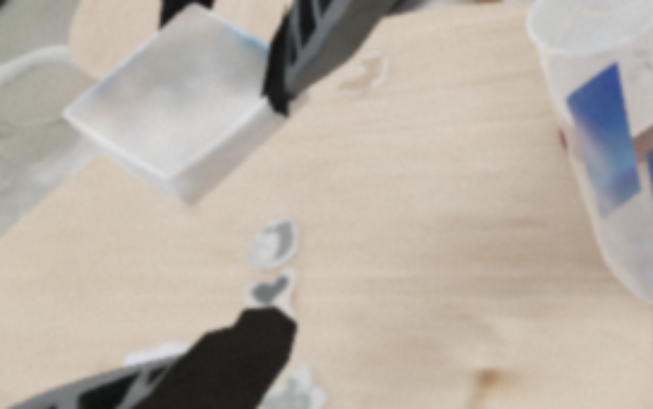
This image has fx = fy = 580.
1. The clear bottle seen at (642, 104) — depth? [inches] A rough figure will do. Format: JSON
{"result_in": 8}
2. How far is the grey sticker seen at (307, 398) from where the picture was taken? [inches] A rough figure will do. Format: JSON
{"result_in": 16}
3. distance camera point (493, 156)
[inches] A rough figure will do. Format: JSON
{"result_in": 18}
